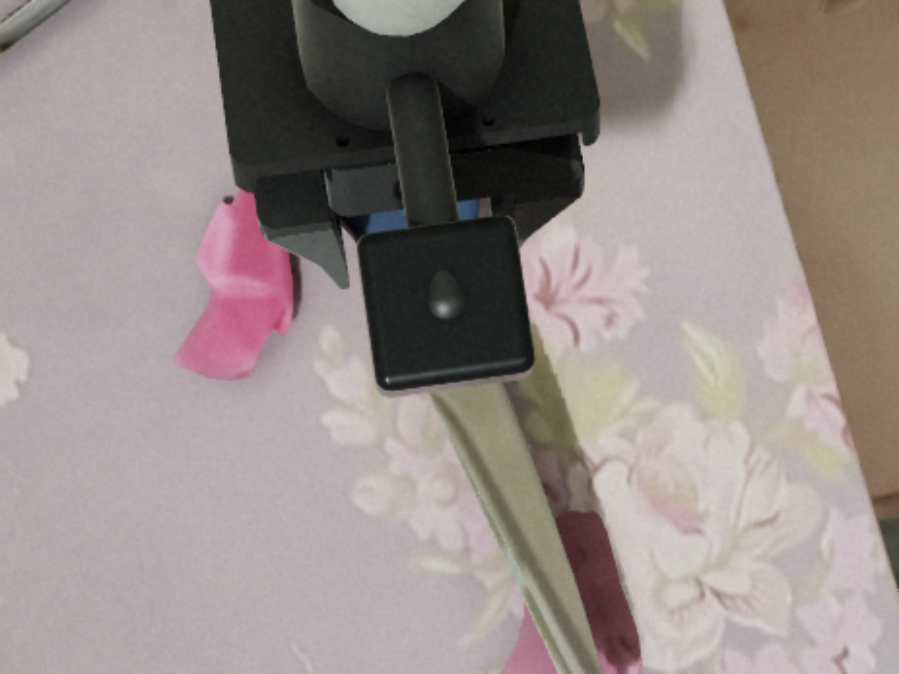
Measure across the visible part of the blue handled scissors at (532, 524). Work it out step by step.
Actual size ≈ 1.8 cm
Opposite edges: (497, 541), (553, 515)
Size in the image = √((553 - 497)² + (541 - 515)²) = 62 px
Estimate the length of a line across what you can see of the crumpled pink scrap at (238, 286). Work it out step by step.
Actual size ≈ 2.9 cm
Opposite edges: (205, 279), (292, 299)
Size in the image = √((292 - 205)² + (299 - 279)²) = 89 px
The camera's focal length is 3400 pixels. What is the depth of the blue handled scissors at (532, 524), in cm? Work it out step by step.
Distance = focal length × actual size / size in the image = 3400 × 1.8 / 62 = 98.7 cm
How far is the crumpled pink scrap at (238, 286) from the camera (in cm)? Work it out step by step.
Distance = focal length × actual size / size in the image = 3400 × 2.9 / 89 = 110.8 cm
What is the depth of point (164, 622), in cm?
102.8
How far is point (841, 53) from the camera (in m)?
2.086
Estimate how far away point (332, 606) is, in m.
1.029
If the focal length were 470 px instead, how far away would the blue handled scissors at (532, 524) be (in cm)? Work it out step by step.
Distance = focal length × actual size / size in the image = 470 × 1.8 / 62 = 13.6 cm
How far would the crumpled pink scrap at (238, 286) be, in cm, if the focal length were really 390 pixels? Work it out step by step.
Distance = focal length × actual size / size in the image = 390 × 2.9 / 89 = 12.7 cm
